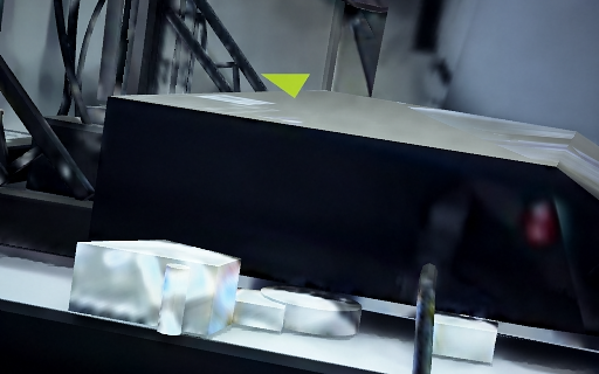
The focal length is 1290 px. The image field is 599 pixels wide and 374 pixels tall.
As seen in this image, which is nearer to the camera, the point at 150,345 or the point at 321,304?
the point at 150,345

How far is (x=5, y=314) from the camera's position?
0.437 m

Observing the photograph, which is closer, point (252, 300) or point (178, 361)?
point (178, 361)

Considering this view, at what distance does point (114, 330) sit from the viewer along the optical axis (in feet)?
1.414

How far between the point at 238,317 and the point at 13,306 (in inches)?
3.03

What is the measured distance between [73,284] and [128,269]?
0.019 metres

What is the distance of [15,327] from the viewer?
437mm

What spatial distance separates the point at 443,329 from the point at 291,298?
56mm

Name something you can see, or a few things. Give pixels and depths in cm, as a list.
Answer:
- white block [194, 284]: 42.7 cm

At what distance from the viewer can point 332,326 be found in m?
0.458

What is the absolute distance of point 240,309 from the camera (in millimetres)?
452

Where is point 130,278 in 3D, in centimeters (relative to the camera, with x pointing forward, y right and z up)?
(42.8, -5.6, -3.0)

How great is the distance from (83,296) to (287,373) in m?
0.073

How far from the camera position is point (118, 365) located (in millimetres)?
431

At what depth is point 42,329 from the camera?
1.428 feet

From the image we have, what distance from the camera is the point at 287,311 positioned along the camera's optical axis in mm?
458

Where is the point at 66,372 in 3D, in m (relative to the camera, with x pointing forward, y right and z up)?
(0.435, -0.079, -0.062)
